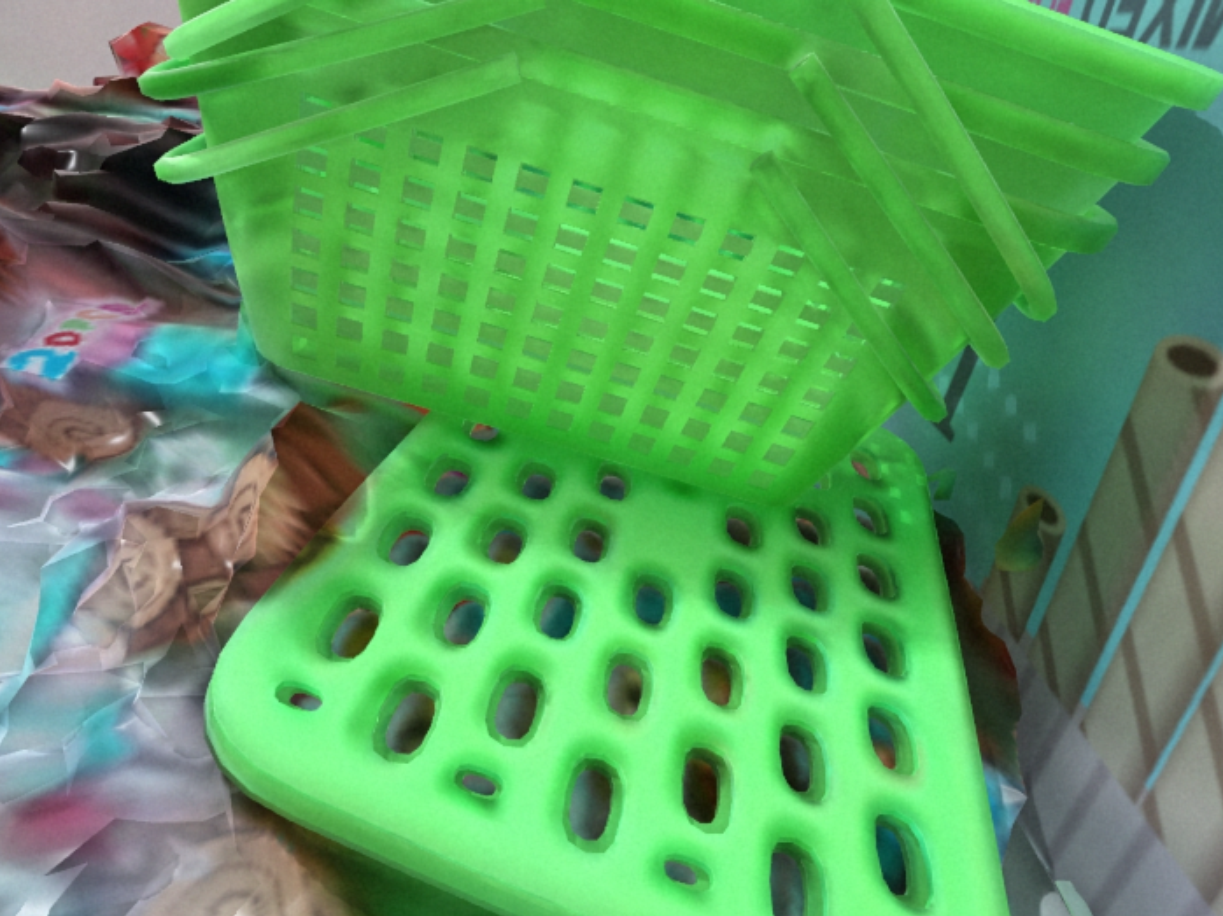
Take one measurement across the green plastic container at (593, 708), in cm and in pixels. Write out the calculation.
Real span ≈ 15.3 cm
Endpoints: (206, 695), (973, 722)
Apparent span = √((973 - 206)² + (722 - 695)²) = 767 px
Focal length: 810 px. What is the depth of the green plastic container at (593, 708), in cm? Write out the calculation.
Depth = focal length × real span / apparent span = 810 × 15.3 / 767 = 16.2 cm
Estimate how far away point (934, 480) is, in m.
0.257
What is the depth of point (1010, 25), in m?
0.132
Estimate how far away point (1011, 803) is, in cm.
18.1
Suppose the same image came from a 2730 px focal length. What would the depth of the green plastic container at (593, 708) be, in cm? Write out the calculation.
Depth = focal length × real span / apparent span = 2730 × 15.3 / 767 = 54.5 cm
